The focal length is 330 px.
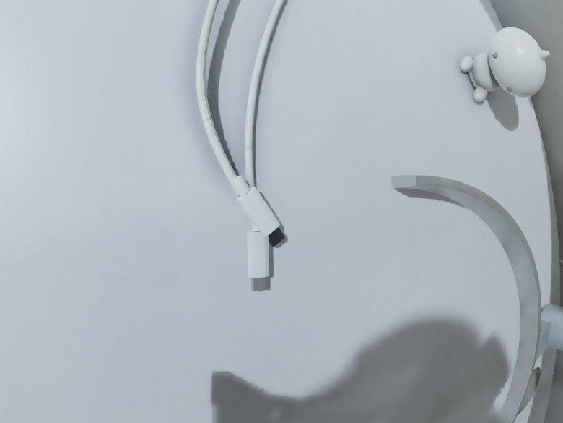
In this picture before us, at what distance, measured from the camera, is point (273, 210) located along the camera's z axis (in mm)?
163

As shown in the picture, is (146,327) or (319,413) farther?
(319,413)

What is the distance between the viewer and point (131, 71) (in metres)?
0.14

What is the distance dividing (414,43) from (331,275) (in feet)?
0.53

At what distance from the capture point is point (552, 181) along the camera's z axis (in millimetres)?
297

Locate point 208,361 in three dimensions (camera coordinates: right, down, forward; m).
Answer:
(-0.035, 0.077, 0.154)

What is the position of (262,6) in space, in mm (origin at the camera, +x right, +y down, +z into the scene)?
(-6, -111, 158)

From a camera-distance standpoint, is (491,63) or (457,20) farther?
(457,20)

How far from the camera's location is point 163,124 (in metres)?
0.14

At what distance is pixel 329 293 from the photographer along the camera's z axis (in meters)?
0.18

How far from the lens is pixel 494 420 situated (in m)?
0.27

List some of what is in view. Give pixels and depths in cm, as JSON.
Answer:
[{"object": "white charging cable", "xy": [259, 63], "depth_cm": 15.4}, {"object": "white figurine", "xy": [507, 67], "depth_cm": 17.8}]

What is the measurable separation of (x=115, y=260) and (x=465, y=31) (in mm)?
299

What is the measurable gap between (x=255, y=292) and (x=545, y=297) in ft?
1.11

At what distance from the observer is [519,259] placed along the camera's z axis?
0.23m

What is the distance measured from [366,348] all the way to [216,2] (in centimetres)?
20.6

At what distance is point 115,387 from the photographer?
13.7 cm

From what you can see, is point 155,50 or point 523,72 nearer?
point 155,50
